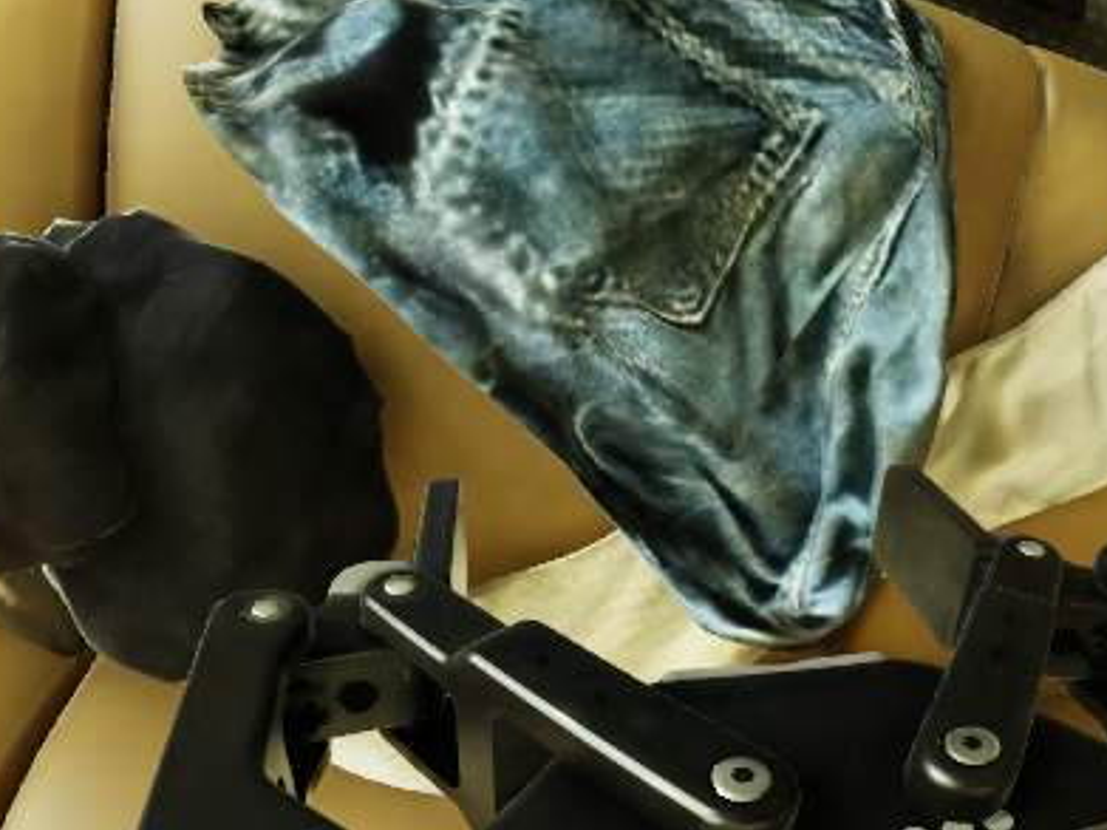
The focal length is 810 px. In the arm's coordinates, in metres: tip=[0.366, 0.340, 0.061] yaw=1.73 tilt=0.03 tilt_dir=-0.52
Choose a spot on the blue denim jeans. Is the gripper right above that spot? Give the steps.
Blue denim jeans: at (491, 114)
Going straight down, the gripper lands at: (605, 315)
Gap right in the image ≈ -0.043 m
Gap up in the image ≈ 0.076 m
Image right, in the arm's axes = (cos(yaw), sin(yaw)) = (cos(1.73), sin(1.73)) = (-0.159, 0.987)
Image up, in the arm's axes = (-sin(yaw), cos(yaw)) = (-0.987, -0.159)
Move = gap right × image right + gap up × image up = -0.043 × (-0.159, 0.987) + 0.076 × (-0.987, -0.159) = (-0.068, -0.055) m
Goal = tip + move = (0.366, 0.340) + (-0.068, -0.055) = (0.298, 0.285) m
Length of the move = √((-0.068)² + (-0.055)²) = 0.087 m
Lined up (within 0.02 m)? 0.087 ≥ 0.02, so no
